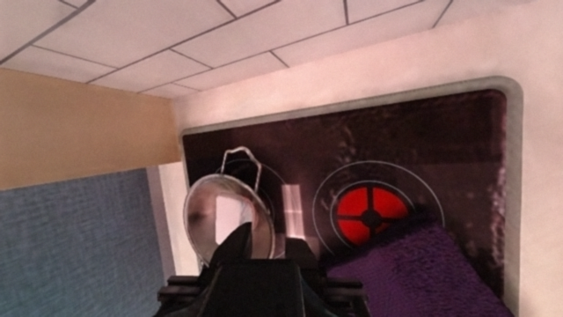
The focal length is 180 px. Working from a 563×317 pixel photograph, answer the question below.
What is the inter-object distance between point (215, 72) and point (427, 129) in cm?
16.2

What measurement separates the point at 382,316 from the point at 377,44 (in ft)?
0.63

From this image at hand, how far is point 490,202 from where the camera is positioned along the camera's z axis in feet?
0.37

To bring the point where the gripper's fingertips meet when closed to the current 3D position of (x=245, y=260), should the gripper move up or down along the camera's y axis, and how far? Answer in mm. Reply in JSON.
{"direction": "up", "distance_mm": 24}

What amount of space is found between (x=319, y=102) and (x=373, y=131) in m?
0.05

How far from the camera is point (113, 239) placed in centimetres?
25.2

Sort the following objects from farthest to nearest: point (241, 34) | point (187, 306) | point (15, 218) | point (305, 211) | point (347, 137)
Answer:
point (15, 218) > point (305, 211) > point (347, 137) > point (241, 34) > point (187, 306)

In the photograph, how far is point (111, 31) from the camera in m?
0.09

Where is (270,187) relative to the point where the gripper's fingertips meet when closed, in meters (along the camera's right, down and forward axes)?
(-0.001, -0.033, 0.037)

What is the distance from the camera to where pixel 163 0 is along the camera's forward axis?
7.4cm

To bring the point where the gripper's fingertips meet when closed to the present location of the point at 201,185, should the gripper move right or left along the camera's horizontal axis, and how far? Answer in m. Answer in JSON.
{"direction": "left", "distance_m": 0.065}

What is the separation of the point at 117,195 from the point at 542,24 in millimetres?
428

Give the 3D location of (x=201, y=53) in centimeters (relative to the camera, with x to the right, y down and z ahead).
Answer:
(-5.1, -6.8, 11.7)

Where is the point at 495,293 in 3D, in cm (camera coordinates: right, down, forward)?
(13.9, 8.8, 11.8)

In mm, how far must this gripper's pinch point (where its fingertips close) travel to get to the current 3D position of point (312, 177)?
60

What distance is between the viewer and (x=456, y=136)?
0.12 metres

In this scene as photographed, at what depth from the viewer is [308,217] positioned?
16.1 cm

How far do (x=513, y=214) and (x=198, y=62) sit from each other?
0.736 ft

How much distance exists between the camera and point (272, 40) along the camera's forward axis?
0.363 feet

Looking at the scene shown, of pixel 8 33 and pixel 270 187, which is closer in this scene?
pixel 8 33

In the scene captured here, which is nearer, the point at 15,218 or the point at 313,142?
the point at 313,142

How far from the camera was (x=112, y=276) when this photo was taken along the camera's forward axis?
0.816 ft

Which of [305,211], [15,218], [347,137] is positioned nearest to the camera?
[347,137]

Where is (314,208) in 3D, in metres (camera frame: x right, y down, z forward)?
(0.029, 0.043, 0.158)

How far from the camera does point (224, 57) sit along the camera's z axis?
12.6 cm

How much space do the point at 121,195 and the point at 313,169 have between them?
0.29 m

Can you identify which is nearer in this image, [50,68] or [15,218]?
[50,68]
